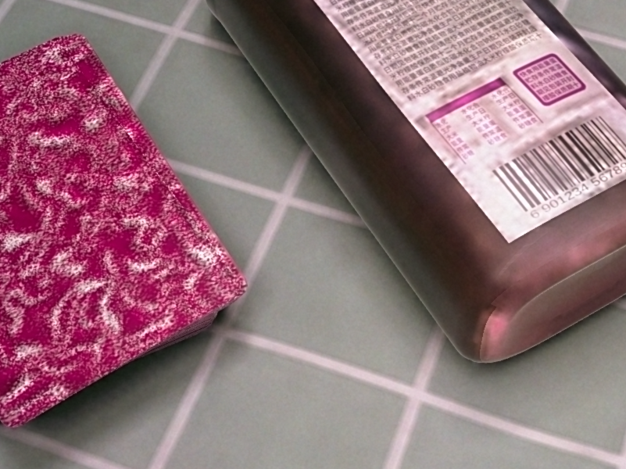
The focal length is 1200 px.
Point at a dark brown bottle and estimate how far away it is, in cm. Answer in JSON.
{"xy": [458, 148], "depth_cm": 25.1}
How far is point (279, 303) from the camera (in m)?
0.279
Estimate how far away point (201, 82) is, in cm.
31.4
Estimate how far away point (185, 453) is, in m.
0.259
